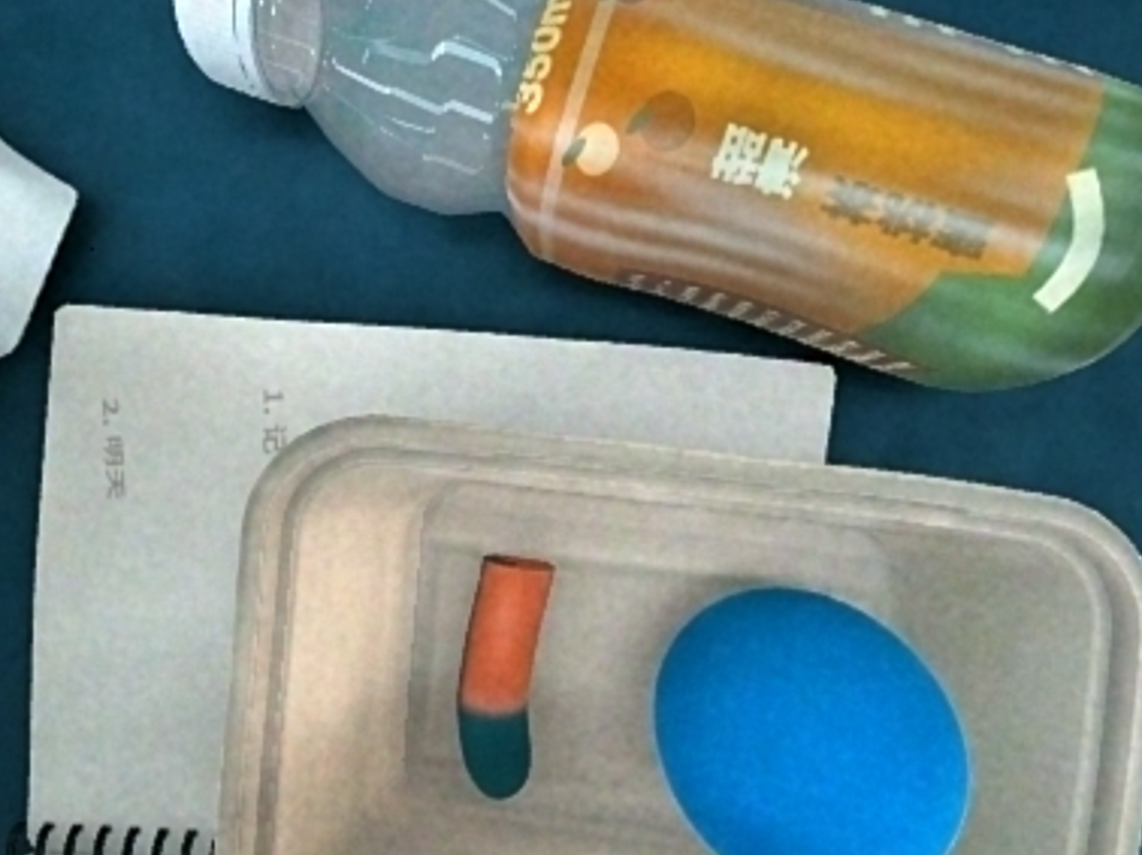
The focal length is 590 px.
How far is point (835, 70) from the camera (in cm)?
10.8
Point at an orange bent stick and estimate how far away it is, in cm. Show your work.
Location: (503, 672)
Opposite edges: (485, 794), (515, 555)
Span in pixels = sqrt((515 - 485)^2 + (794 - 555)^2) = 241 px
Physical span ≈ 6.0 cm
Depth = focal length * physical span / span in pixels = 590 * 6.0 / 241 = 14.7 cm
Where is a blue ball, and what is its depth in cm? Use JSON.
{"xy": [874, 753], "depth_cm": 10.6}
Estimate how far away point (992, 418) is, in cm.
17.0
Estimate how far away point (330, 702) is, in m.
0.137
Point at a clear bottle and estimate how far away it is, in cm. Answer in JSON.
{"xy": [750, 152], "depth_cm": 10.9}
